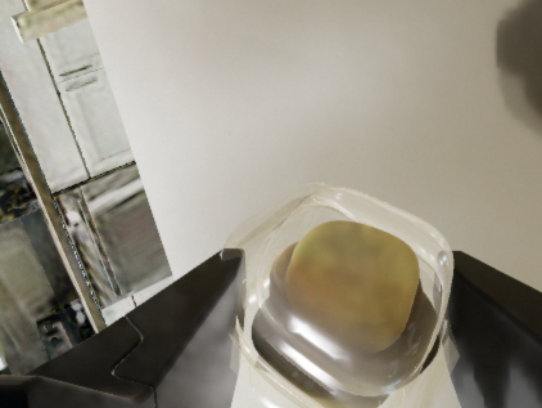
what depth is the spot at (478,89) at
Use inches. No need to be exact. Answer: 6 inches.
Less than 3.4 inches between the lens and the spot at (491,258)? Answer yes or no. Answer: No.
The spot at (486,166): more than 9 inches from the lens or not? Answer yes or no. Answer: No.
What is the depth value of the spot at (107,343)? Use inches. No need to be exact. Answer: 3 inches.
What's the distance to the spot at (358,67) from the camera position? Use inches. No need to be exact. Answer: 8 inches.
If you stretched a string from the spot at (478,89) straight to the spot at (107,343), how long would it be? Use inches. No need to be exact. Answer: 5 inches.
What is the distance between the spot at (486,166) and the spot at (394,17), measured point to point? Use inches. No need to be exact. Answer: 2 inches.
